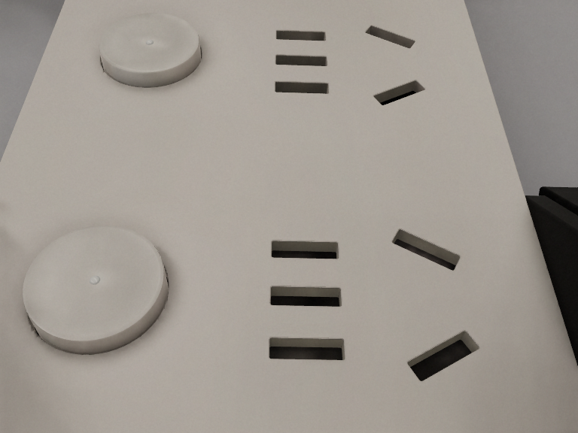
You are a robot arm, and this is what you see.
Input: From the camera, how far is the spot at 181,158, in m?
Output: ~0.082 m
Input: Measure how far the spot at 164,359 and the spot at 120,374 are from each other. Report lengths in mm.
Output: ~4 mm
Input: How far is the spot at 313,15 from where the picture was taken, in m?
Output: ~0.103 m
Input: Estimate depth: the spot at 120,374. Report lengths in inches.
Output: ~2.5 in
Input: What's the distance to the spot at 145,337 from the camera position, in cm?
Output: ~6.5 cm
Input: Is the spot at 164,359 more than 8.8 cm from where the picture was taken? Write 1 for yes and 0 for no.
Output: 0
